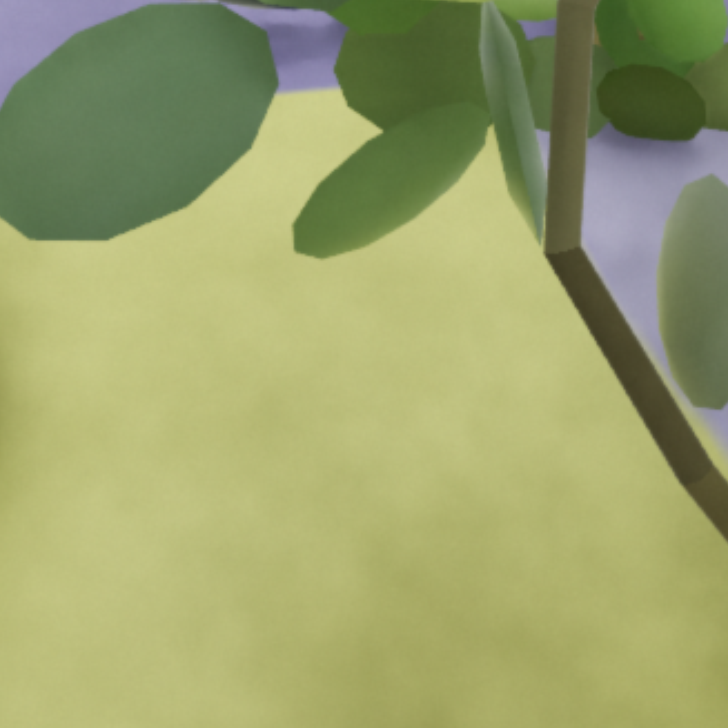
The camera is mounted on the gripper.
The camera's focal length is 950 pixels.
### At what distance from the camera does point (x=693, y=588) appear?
7.7cm.

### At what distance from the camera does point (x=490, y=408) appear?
8.9cm.

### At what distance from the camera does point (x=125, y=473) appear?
8.5cm.

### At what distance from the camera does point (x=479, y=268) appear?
10.2cm.

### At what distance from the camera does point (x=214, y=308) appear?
9.8cm.

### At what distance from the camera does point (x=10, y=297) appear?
9.9cm.

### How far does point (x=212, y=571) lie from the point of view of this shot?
7.8cm.

